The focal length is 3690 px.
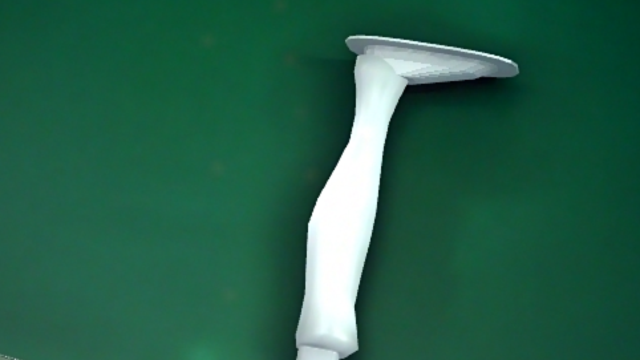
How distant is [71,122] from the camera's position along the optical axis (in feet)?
5.931

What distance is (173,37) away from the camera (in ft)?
6.013

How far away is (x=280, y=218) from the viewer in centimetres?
177.9

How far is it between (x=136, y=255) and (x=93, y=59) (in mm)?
115

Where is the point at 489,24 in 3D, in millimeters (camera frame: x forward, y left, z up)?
(1835, -84, 77)

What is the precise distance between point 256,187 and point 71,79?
11.2cm

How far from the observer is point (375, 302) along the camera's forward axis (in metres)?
1.755

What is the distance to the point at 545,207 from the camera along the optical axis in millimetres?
1781

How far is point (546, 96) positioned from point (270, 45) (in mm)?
139

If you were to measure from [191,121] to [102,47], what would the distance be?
0.206 ft

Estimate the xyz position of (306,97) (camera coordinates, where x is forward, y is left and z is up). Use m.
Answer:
(1.814, 0.007, 0.041)

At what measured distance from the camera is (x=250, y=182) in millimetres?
1790

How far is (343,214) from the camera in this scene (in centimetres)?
174.8

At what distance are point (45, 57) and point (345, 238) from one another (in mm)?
192

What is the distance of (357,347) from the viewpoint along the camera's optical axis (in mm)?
1728

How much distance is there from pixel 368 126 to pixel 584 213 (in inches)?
4.42

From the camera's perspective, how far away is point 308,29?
1.834m

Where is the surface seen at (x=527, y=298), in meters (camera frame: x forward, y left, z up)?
(1.756, -0.099, -0.056)
